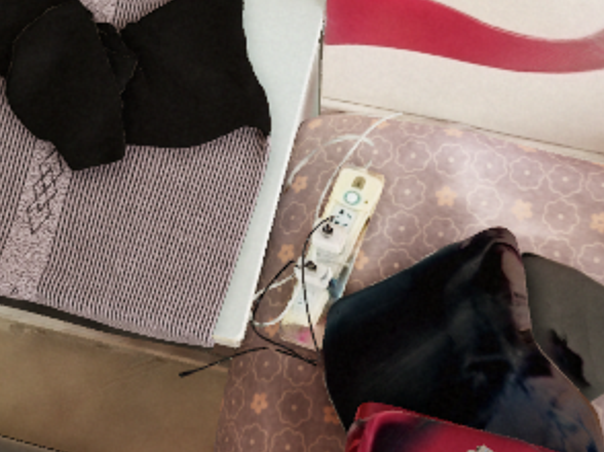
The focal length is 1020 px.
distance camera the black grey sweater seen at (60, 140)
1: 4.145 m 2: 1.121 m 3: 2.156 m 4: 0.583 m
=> 2
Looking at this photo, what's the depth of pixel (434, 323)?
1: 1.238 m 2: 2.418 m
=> 1
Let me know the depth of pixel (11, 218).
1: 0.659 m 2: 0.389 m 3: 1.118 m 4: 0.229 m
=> 3
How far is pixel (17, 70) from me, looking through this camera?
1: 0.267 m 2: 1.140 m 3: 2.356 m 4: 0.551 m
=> 2
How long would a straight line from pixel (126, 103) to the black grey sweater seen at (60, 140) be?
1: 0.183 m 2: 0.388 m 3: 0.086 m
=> 3
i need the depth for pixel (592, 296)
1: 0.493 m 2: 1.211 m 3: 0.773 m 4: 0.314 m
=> 2
